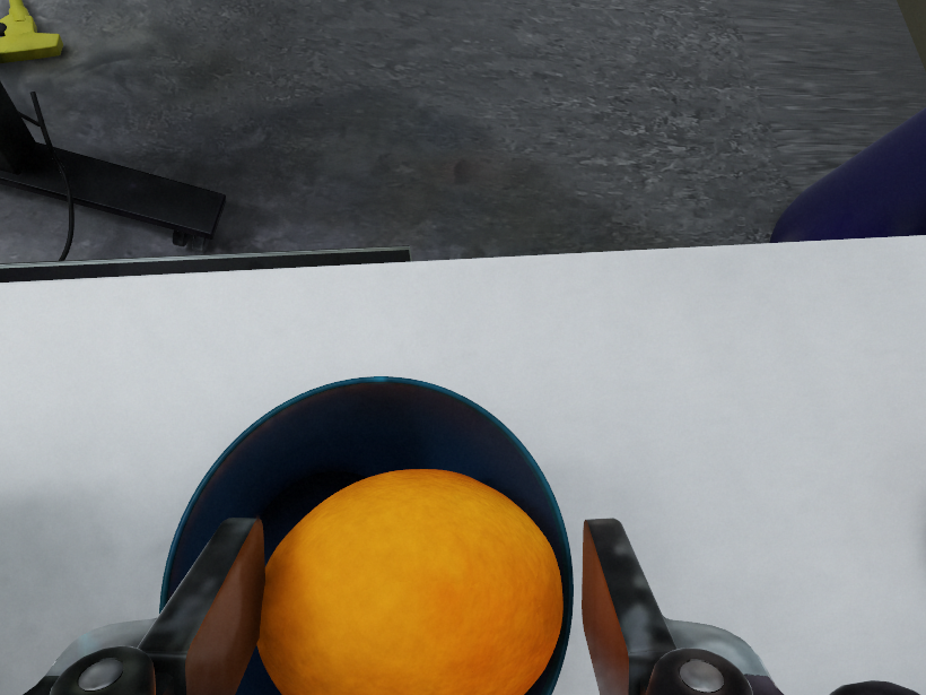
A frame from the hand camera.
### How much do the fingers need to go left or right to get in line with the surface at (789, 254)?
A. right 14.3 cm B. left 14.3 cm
A.

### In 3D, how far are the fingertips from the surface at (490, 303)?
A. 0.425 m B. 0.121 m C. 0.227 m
B.

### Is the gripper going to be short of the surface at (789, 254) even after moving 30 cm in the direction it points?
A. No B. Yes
A.

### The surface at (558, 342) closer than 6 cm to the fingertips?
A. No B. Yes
A.

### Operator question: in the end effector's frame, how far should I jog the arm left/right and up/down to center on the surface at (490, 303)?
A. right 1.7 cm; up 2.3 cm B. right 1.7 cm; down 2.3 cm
A.

